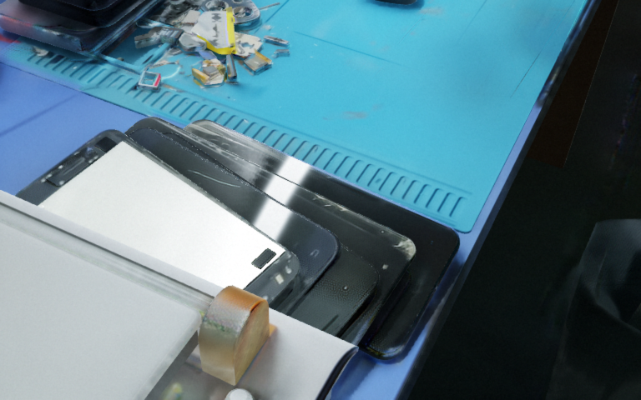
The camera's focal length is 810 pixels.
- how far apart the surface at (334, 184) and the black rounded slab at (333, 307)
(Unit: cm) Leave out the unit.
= 8.3
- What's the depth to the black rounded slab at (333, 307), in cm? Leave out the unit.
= 33.2
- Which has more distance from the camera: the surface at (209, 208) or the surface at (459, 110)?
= surface at (459, 110)
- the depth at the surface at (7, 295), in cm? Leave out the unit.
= 21.6
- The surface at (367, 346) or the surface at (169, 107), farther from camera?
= surface at (169, 107)
